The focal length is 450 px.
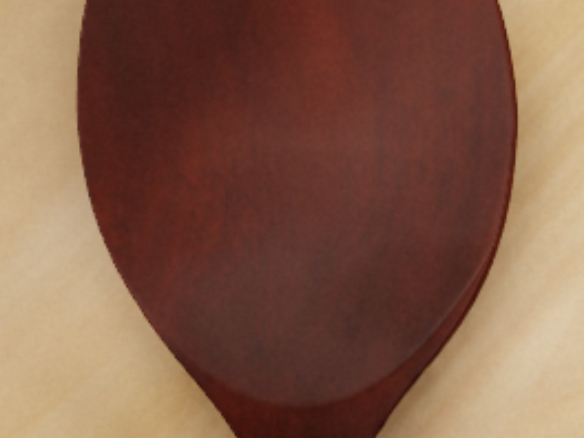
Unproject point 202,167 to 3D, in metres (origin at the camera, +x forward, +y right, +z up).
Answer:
(0.090, -0.014, 0.008)

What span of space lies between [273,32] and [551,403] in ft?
0.30

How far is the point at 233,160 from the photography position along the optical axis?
0.09 m

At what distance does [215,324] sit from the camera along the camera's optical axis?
0.09 meters

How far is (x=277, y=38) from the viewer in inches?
3.41

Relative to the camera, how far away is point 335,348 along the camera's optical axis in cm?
8.0

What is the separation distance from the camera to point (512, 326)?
0.280ft

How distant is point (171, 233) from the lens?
89 mm

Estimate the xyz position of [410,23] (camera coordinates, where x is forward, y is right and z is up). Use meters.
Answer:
(0.079, 0.022, 0.032)

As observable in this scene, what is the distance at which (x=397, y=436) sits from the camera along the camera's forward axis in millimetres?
89

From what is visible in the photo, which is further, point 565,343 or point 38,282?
point 38,282

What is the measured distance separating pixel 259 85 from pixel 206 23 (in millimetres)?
13

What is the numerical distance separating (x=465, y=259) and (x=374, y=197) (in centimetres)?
2.1

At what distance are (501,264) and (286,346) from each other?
0.155 feet

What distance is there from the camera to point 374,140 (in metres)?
0.08
